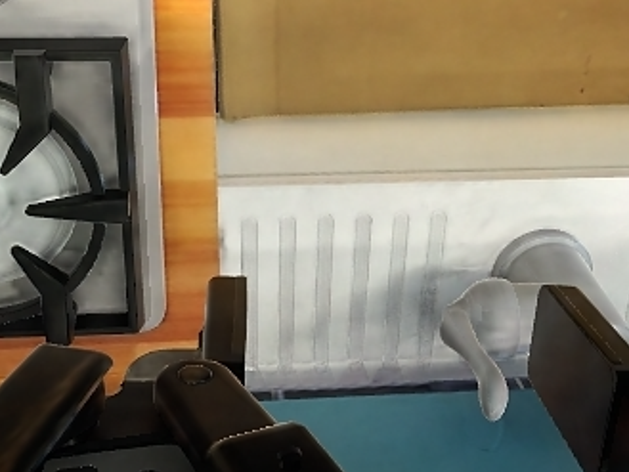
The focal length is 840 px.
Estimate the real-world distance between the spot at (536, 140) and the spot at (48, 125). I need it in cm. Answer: approx 25.6 centimetres
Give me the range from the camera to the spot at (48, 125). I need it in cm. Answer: 32.8 centimetres.
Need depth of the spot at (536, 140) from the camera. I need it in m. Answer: Looks like 0.453 metres.
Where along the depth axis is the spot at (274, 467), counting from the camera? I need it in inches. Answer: The camera is 3.7 inches from the spot at (274, 467).
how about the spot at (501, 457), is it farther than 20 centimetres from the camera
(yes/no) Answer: yes
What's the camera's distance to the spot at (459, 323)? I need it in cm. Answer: Depth: 36.7 centimetres.
